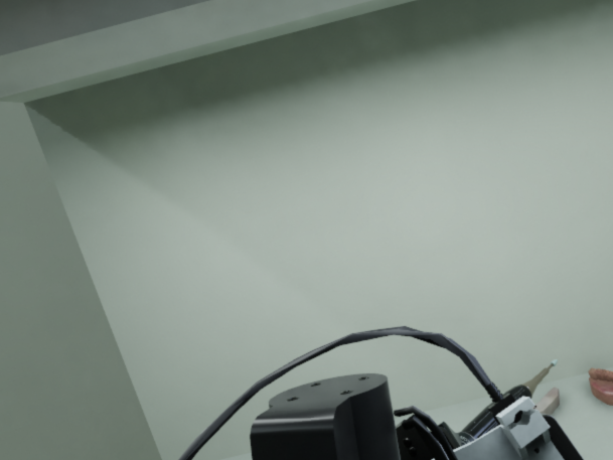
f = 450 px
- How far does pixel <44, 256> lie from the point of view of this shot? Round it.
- 123 centimetres.
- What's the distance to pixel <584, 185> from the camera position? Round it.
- 49 centimetres.
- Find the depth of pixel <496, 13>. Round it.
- 47 centimetres.
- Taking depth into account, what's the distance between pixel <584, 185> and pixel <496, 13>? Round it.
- 23 centimetres.
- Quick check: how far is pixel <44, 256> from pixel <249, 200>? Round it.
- 87 centimetres.
